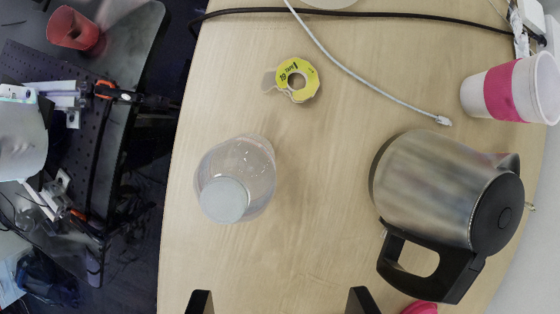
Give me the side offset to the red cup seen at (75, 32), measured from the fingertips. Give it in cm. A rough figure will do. left: 31
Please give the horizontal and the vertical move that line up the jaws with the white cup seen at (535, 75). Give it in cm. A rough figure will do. right: 29; up: 13
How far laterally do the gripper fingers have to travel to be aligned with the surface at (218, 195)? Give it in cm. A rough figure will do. left: 3
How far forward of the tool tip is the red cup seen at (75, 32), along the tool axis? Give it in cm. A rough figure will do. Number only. 23
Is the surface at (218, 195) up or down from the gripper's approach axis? up
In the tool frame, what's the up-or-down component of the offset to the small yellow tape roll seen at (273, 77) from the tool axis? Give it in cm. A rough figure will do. up: 12
